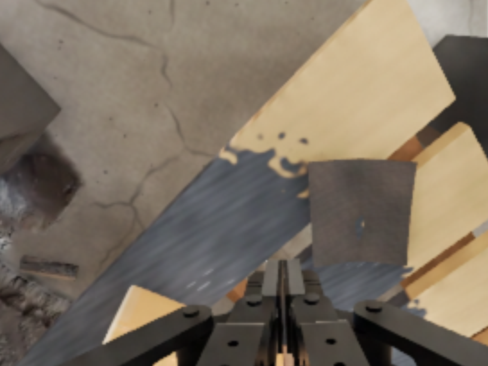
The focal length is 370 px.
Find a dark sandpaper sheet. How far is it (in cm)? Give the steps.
Pixel: (388, 216)
Opposite edges: (310, 213), (410, 211)
Apparent size = √((410 - 310)² + (213 - 211)²) = 100 px
Physical size ≈ 7.8 cm
Distance from the camera = focal length × physical size / apparent size = 370 × 7.8 / 100 = 28.9 cm
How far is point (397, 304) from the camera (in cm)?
35.3
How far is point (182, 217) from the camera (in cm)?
28.9
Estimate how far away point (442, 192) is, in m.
0.291
